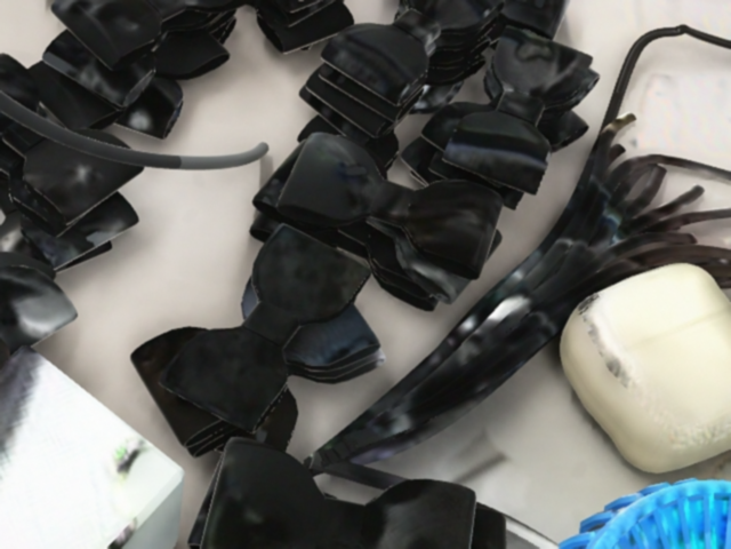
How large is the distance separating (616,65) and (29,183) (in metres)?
0.232

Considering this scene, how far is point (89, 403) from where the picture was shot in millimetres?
307

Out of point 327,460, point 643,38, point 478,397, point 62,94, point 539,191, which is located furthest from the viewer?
point 643,38

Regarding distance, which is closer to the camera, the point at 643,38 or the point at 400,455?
the point at 400,455

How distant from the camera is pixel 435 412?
13.45 inches

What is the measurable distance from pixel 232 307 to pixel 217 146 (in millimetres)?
66

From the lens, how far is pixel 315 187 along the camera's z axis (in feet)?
1.206

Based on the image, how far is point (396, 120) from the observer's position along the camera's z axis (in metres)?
0.397

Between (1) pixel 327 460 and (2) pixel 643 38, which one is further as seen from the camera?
(2) pixel 643 38

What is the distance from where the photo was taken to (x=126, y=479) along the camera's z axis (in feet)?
0.972

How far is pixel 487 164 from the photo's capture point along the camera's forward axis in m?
0.378

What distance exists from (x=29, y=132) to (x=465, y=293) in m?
0.146

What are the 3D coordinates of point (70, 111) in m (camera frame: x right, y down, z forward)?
(-0.097, -0.053, 0.396)

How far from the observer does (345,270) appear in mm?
353

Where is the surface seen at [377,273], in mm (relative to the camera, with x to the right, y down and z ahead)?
(4, 0, 385)

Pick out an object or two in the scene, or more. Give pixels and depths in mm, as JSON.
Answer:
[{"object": "grey cable", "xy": [34, 121], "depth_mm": 302}, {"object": "black bow", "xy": [314, 277], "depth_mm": 350}]

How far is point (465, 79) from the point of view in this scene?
17.21 inches

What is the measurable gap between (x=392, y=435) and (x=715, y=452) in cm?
9.7
